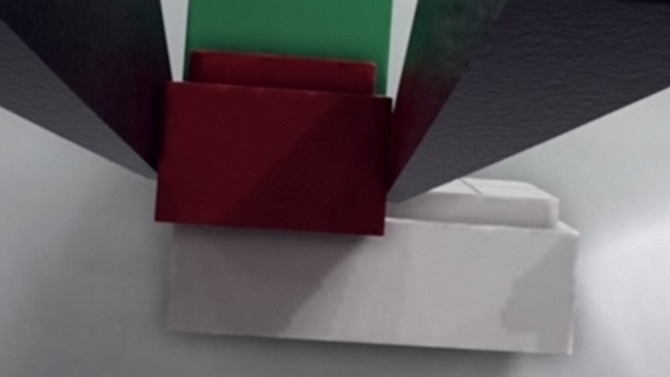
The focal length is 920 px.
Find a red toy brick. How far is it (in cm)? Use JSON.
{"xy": [317, 125], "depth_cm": 12.6}
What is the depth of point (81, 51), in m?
0.097
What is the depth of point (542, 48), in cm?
7.3
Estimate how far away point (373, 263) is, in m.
0.143
